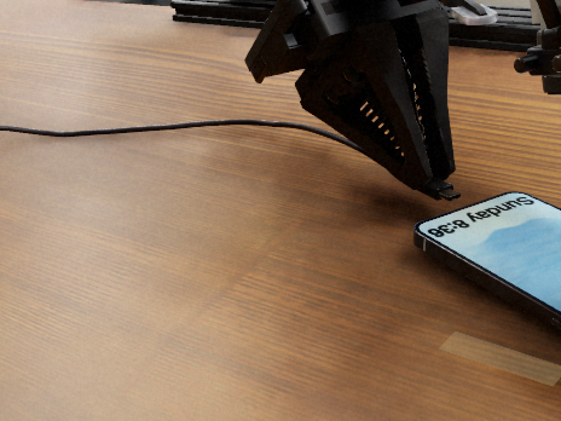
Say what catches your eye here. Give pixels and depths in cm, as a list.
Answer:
- black charging cable [324, 134]: 44.1 cm
- small black cable plug [440, 188]: 36.8 cm

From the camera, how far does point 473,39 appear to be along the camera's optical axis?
612mm

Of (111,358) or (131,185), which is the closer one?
(111,358)

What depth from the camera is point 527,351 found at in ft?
0.92

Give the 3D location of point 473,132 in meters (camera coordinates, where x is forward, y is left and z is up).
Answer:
(0.463, -0.116, 0.047)

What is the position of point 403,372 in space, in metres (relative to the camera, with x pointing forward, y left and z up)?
(0.276, -0.044, -0.058)

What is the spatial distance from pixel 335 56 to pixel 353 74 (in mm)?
13

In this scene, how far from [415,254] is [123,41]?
453mm

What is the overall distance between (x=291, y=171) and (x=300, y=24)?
0.10 meters

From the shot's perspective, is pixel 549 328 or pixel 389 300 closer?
pixel 549 328

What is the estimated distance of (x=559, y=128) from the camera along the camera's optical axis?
18.04 inches

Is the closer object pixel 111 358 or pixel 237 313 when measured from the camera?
pixel 111 358

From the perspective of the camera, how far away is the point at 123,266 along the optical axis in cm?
35.4

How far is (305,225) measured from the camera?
376 mm

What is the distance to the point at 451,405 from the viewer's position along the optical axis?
0.26 metres

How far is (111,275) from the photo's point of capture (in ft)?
1.14

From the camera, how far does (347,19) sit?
0.35m

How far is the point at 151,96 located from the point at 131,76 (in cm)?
5.6
